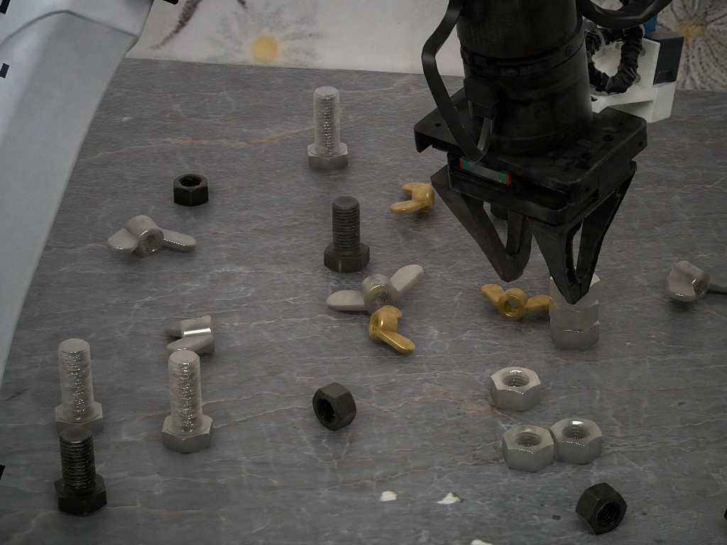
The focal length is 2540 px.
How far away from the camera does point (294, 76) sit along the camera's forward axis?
1685 mm

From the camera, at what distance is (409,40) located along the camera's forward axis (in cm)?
172.2

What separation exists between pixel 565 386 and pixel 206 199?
29.4 cm

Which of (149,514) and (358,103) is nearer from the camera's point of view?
(149,514)

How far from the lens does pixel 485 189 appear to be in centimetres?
125.5

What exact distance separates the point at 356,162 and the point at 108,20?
1.996ft

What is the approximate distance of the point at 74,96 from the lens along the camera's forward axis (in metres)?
0.98

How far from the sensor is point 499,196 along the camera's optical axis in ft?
4.10

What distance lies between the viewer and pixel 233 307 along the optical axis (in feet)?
4.63

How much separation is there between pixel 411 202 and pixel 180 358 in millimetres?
271

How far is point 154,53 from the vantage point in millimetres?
1756

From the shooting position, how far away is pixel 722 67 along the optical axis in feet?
5.56

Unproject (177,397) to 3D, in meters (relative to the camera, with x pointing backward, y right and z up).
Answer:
(-1.272, -0.093, -0.062)

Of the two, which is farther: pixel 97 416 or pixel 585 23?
pixel 585 23

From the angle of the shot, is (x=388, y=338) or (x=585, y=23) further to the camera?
(x=585, y=23)

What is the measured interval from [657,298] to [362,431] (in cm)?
21.3

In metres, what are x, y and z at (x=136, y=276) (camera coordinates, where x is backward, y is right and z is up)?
(-1.445, -0.129, -0.002)
